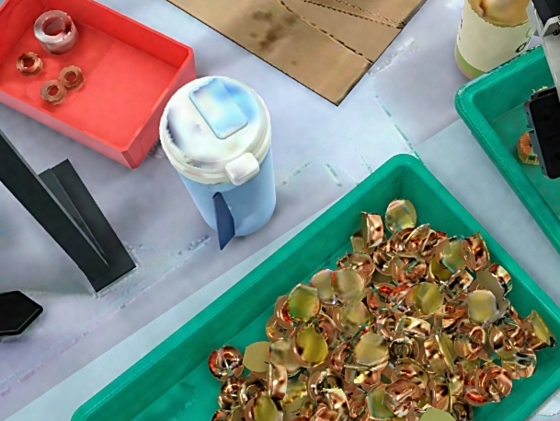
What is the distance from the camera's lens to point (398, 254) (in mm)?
828

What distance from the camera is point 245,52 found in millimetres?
967

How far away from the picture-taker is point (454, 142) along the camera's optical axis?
0.92 m

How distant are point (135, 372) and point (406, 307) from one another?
0.760ft

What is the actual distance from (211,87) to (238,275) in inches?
8.42

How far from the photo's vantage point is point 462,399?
31.54 inches

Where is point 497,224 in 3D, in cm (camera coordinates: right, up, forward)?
(20.7, -1.4, 88.7)

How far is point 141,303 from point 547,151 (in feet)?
1.30

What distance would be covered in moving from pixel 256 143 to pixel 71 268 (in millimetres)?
263

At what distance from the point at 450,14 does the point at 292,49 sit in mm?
170

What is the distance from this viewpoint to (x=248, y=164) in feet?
2.39

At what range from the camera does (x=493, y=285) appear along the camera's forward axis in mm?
817

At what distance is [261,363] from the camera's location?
0.83 metres

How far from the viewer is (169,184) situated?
0.92 metres

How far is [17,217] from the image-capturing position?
36.45 inches

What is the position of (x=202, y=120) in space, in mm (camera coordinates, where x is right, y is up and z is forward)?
(-59, 70, 740)

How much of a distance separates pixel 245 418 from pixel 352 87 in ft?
1.12

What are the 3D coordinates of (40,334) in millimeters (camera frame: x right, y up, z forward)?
(-212, -110, 887)
